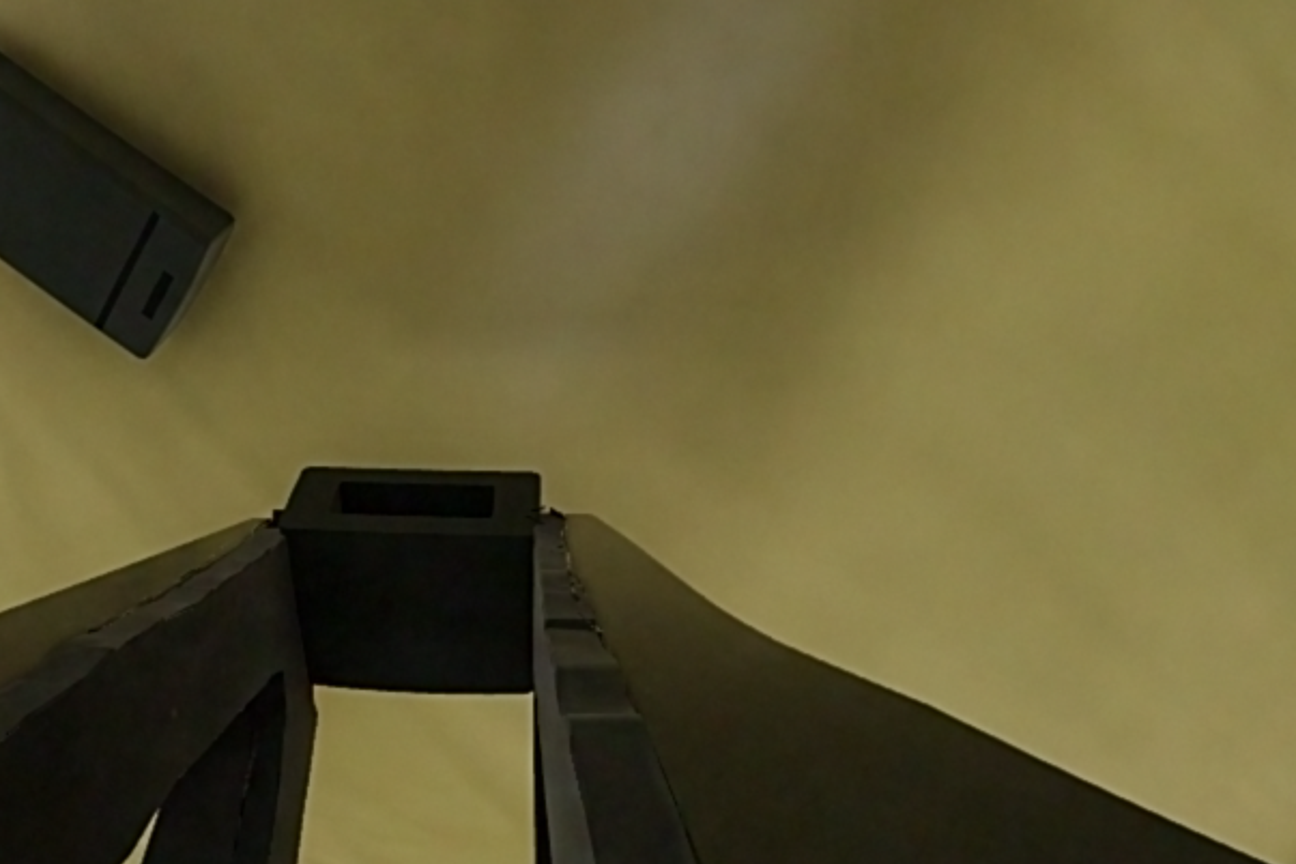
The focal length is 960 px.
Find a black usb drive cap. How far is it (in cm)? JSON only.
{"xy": [450, 602], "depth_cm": 7.0}
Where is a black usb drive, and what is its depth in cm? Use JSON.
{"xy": [69, 192], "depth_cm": 9.2}
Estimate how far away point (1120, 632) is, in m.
0.12
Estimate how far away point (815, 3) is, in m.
0.09
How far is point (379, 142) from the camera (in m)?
0.10
